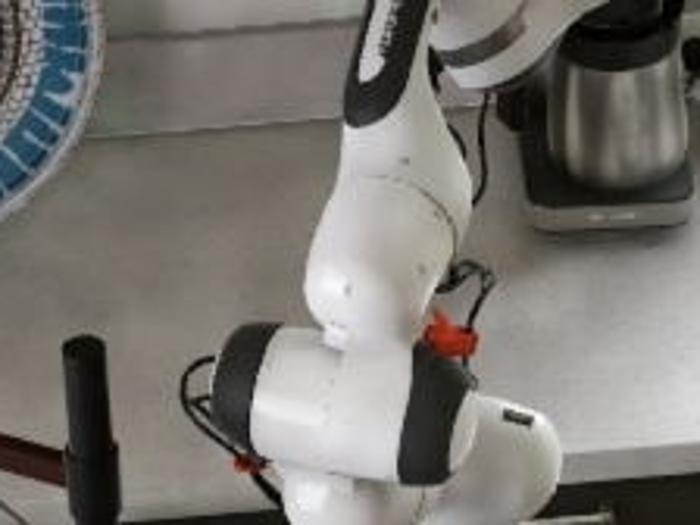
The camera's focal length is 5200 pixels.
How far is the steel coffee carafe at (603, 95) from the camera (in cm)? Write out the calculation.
Actual span ≈ 13.6 cm
Edge pixels: (546, 95), (683, 95)
Span in the image = 683 - 546 = 137 px
Distance = focal length * actual span / span in the image = 5200 * 13.6 / 137 = 516.2 cm
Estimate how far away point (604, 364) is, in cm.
506.9
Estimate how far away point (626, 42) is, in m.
5.15
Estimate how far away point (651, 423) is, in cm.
498.7
